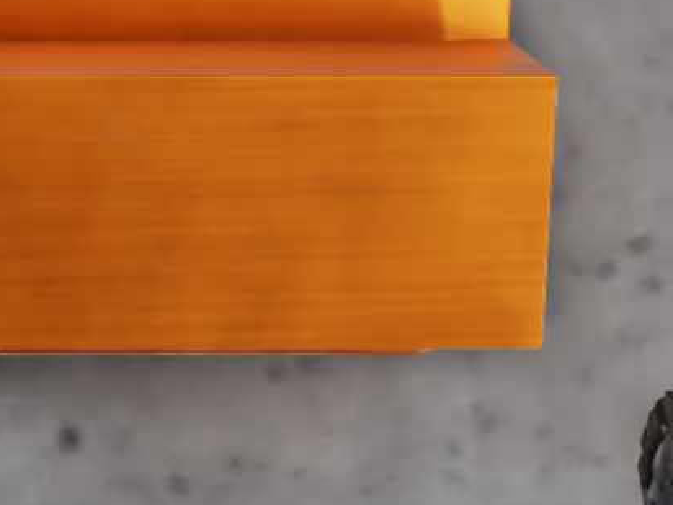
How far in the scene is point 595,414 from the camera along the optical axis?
0.475ft

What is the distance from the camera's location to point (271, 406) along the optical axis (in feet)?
0.466

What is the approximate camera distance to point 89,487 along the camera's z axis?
0.143m

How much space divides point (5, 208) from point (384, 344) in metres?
0.033

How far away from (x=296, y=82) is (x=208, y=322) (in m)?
0.021

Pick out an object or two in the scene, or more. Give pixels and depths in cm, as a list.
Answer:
- orange block (270,210): 11.0 cm

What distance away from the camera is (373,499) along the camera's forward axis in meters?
0.146

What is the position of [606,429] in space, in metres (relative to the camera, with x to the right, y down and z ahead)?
(0.028, 0.018, 0.145)

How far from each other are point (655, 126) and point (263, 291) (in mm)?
47

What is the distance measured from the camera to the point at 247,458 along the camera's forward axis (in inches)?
5.65

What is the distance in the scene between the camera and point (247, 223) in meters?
0.111

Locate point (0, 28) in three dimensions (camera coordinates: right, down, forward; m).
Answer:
(-0.030, -0.020, 0.122)

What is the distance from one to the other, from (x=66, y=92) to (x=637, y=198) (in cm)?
6.0

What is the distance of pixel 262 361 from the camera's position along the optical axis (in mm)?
140

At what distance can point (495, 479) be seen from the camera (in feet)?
0.479
